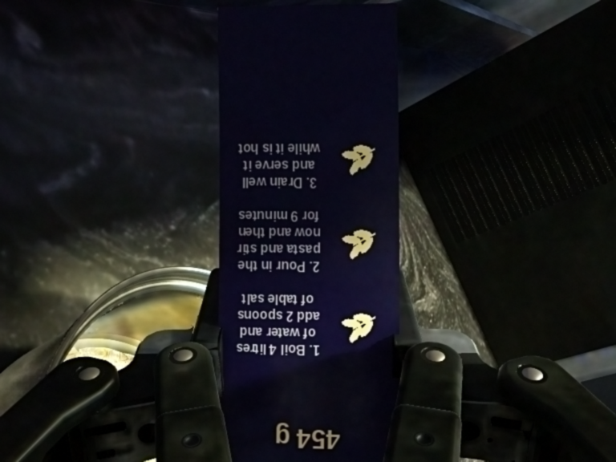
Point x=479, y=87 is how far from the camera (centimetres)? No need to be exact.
75
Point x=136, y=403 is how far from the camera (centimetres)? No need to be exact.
13
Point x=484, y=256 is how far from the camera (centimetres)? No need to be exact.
78
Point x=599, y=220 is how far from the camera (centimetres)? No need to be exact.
71
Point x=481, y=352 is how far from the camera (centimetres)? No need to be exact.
78
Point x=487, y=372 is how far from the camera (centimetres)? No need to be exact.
14
